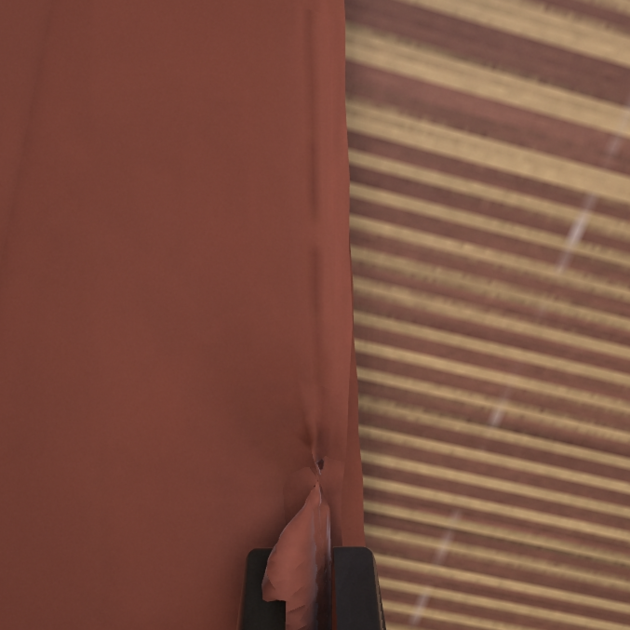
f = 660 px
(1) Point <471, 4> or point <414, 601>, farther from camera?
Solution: Point <414, 601>.
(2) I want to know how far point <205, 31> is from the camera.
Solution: 0.112 m.
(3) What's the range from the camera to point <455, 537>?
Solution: 0.188 m.
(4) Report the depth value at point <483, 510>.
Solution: 0.186 m.
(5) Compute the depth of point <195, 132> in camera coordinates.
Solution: 0.115 m.
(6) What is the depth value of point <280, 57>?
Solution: 0.108 m.
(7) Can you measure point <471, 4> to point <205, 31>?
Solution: 0.065 m.
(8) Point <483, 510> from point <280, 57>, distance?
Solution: 0.135 m.
